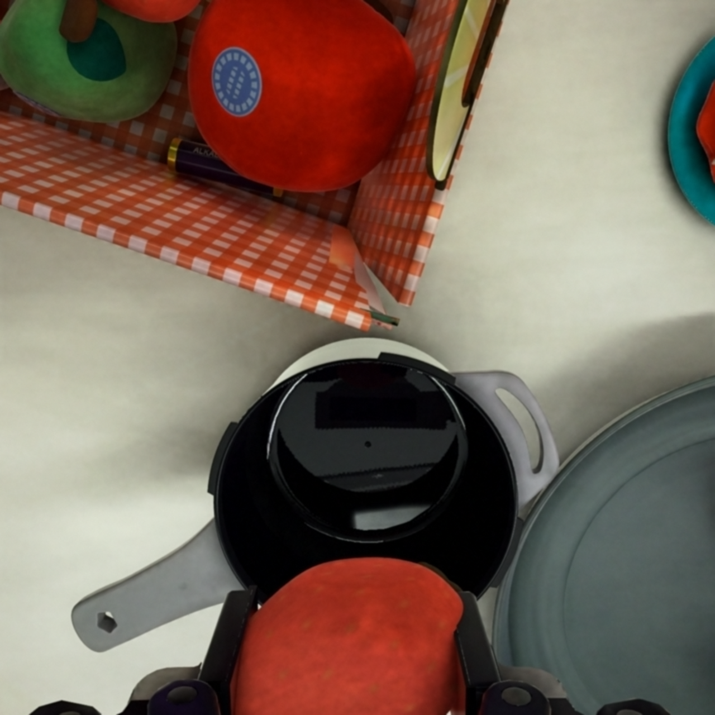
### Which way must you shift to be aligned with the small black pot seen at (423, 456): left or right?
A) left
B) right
B) right

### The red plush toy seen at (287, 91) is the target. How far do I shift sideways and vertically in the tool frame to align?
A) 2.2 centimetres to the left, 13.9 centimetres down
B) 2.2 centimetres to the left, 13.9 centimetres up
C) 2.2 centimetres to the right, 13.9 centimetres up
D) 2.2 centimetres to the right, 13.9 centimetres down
B) 2.2 centimetres to the left, 13.9 centimetres up

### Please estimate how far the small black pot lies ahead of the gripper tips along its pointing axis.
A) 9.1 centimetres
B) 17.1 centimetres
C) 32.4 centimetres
B) 17.1 centimetres

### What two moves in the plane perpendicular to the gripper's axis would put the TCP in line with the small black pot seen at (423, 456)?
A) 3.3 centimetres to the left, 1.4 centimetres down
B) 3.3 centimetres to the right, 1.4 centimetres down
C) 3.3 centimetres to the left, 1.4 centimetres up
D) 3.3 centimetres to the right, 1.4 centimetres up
B) 3.3 centimetres to the right, 1.4 centimetres down

